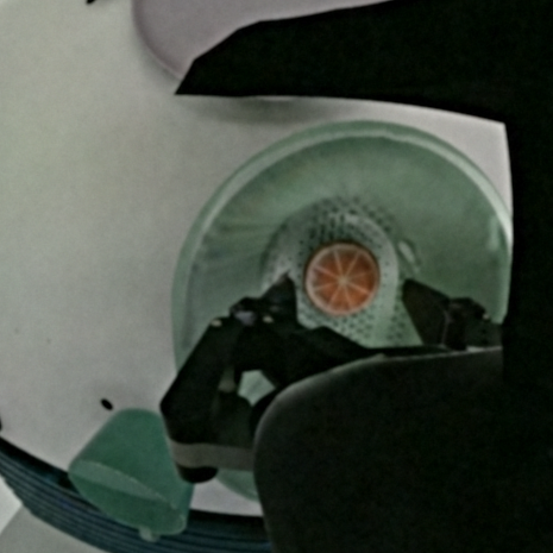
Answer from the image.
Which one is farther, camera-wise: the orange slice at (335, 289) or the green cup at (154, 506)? In this photo, of the orange slice at (335, 289) and the green cup at (154, 506), the more distant one is the green cup.
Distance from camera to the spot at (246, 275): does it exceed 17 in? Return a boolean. False
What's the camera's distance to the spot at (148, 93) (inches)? The z-distance from the camera to the spot at (148, 93) is 7.6 in.
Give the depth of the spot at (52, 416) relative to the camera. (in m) The spot at (52, 416) has a depth from the camera of 0.301 m.
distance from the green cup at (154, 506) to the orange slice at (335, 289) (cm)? In the real scene, the green cup at (154, 506) and the orange slice at (335, 289) are separated by 30.6 cm, point to point.
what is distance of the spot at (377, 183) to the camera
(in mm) From where the picture was taken, the spot at (377, 183) is about 159 mm away.
